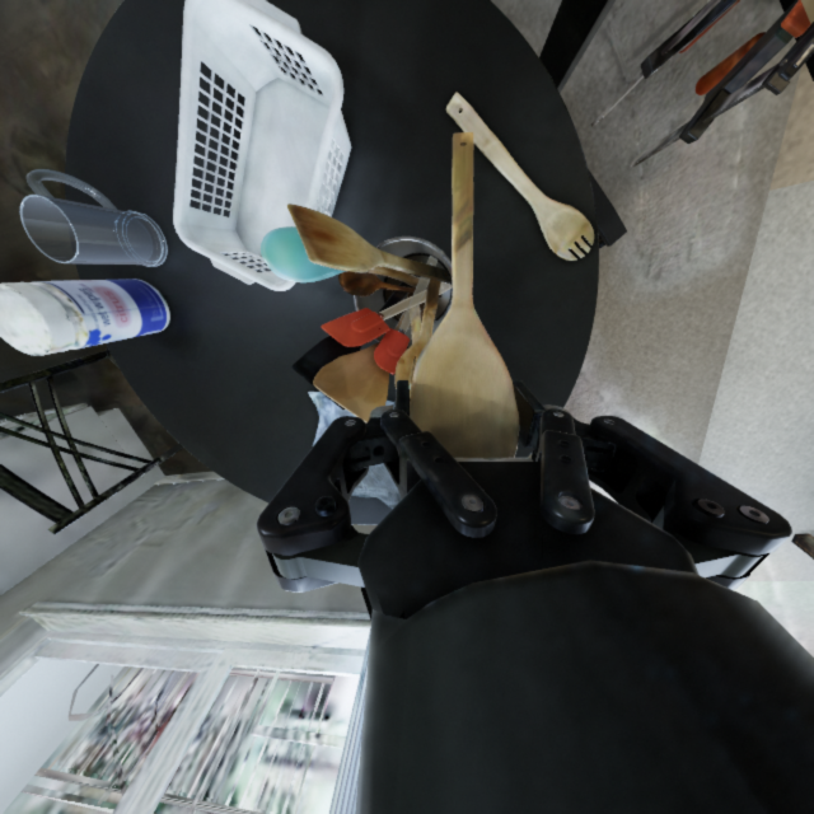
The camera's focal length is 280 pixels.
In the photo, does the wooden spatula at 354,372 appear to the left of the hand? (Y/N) Y
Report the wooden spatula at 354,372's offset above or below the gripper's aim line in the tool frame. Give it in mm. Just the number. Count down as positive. +61
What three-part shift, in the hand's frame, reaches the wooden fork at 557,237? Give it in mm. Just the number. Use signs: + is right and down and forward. [+211, -91, +375]
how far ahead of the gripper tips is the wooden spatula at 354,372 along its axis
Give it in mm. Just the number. 180
